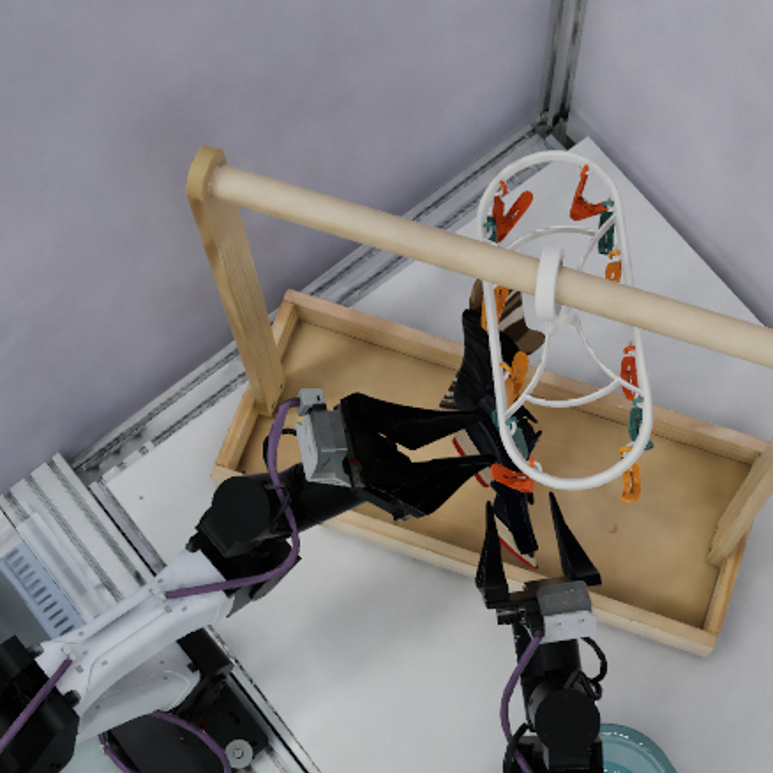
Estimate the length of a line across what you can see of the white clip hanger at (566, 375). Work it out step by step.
Actual size ≈ 12.6 cm
Opposite edges: (494, 380), (647, 371)
Size in pixels = √((647 − 494)² + (380 − 371)²) = 153 px
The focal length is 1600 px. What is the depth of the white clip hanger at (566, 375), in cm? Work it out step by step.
Distance from the camera = focal length × actual size ÷ size in pixels = 1600 × 12.6 ÷ 153 = 131.8 cm
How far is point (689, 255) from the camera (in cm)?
187.0
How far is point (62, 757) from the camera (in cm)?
138.2
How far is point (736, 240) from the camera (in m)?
1.807
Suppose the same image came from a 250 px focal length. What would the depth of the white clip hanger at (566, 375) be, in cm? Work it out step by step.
Distance from the camera = focal length × actual size ÷ size in pixels = 250 × 12.6 ÷ 153 = 20.6 cm
